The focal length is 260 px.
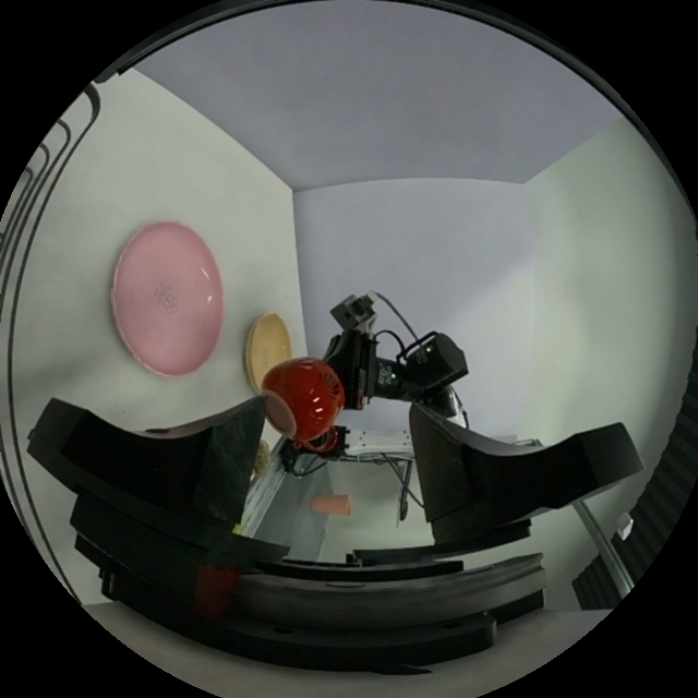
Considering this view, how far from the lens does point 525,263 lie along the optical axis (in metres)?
0.723

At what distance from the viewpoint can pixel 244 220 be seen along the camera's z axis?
0.462 meters

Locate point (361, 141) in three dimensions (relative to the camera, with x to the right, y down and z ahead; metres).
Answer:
(0.031, -0.506, 0.480)

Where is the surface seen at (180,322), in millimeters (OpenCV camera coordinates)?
(-230, -36, 296)

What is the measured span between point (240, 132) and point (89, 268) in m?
0.433

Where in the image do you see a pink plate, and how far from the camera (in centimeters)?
(166, 307), 26.8 centimeters

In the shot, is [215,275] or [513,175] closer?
[215,275]

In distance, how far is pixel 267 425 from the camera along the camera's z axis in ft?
1.776

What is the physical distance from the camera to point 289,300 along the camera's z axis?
0.716m

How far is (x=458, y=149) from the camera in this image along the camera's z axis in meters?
0.496

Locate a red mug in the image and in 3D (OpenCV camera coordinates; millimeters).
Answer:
[305,387], at (-37, 33, 216)

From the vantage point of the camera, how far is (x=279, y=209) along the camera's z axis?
638 mm

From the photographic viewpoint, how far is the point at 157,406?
0.249 meters

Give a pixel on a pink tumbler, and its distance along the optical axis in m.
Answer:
[336,502], 0.739 m

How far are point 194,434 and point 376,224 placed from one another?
836 mm

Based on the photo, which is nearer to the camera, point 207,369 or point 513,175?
point 207,369

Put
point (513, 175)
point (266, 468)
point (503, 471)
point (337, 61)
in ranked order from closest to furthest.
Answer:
point (503, 471) → point (337, 61) → point (266, 468) → point (513, 175)

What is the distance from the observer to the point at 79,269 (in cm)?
13.9

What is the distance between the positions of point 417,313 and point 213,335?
0.657 meters

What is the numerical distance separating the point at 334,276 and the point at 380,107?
0.558 metres
